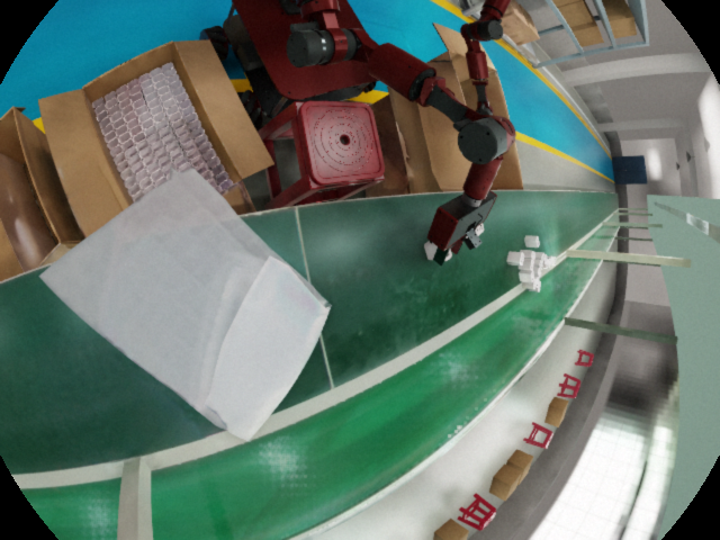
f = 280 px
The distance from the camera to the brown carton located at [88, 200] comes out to 17.3 inches.
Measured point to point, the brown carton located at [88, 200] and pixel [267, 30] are 32.1 inches apart.
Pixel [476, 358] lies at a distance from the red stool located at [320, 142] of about 32.9 inches.
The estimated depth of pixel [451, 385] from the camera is 29.5 inches.
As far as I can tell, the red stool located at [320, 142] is 30.9 inches from the camera.
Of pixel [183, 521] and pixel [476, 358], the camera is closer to pixel [183, 521].
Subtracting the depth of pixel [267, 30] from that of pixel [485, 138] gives -15.7 inches.
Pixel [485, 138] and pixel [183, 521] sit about 35.1 inches from each other.
